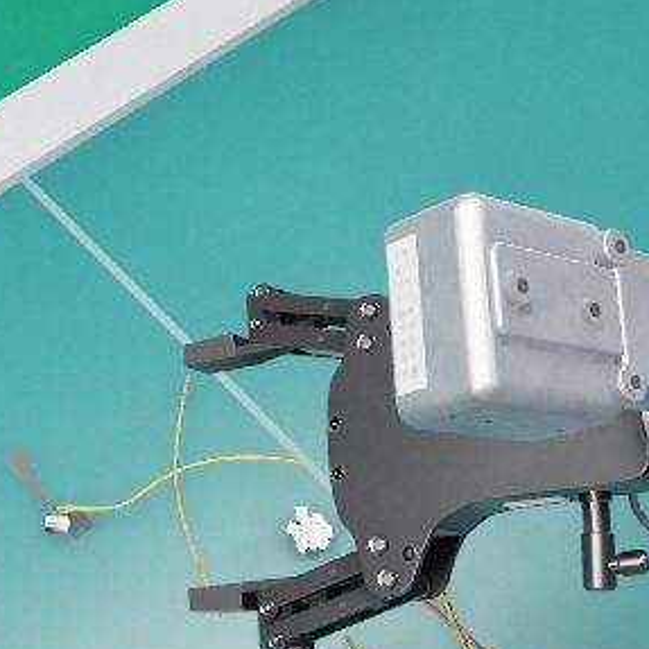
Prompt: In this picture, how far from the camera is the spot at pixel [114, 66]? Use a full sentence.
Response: From where the picture was taken, the spot at pixel [114, 66] is about 72.1 cm away.

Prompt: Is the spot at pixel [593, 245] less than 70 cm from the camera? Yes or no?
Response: Yes

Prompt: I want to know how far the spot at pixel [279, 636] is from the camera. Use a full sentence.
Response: In this image, the depth of the spot at pixel [279, 636] is roughly 41.4 cm.

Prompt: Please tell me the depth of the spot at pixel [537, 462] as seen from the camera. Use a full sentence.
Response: As far as I can tell, the spot at pixel [537, 462] is 38.4 cm from the camera.

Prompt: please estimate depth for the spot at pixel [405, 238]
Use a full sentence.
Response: In this image, the depth of the spot at pixel [405, 238] is roughly 27.8 cm.

